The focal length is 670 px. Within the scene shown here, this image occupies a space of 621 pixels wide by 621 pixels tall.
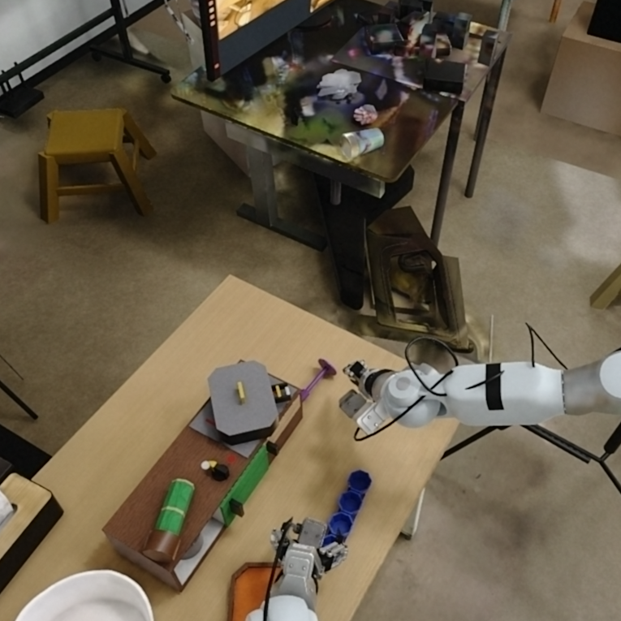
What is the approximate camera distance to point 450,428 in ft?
4.628

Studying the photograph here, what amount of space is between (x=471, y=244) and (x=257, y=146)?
1111 mm

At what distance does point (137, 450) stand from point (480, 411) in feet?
2.393

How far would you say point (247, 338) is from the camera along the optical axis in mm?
1574

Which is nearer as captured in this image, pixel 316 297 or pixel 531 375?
pixel 531 375

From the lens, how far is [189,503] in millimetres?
1198

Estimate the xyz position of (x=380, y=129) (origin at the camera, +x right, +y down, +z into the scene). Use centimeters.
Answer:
(21.7, -55.9, 205.8)

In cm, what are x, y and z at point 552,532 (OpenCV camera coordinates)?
(74.7, 68.5, 199.9)

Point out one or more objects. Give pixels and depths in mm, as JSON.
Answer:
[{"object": "tissue box", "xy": [26, 493], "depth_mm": 1256}, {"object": "lid", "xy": [233, 407], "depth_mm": 1271}]

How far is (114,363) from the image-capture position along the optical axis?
2438 mm

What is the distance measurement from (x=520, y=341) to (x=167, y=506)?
1.691 metres

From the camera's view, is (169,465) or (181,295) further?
(181,295)

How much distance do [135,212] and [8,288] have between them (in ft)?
1.980

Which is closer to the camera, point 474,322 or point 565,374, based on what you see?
point 565,374

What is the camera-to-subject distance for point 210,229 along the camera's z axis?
9.436 feet

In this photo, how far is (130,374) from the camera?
240.5 cm

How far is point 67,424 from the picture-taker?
7.477ft

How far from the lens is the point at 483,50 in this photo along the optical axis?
7.351ft
